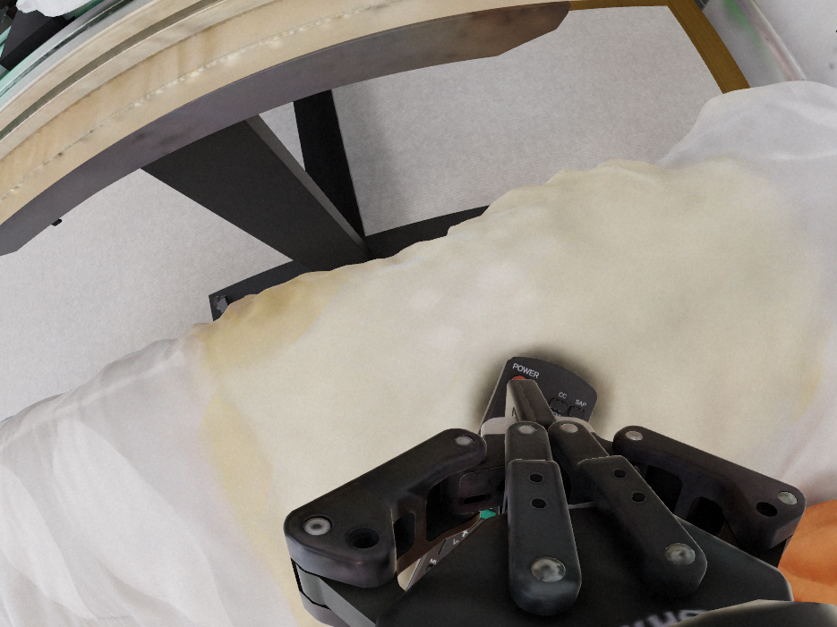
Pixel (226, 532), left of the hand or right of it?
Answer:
left
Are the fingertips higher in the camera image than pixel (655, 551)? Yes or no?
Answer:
yes
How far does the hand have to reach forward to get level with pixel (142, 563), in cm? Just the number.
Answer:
1.1
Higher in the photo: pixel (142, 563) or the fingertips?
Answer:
the fingertips
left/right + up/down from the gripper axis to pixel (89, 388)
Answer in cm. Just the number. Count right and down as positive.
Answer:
-27.2, 2.8
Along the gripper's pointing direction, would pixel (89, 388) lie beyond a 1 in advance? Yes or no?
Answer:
yes
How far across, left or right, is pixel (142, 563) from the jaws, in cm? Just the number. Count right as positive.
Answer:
-22.4
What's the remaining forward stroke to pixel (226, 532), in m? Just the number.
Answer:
0.022
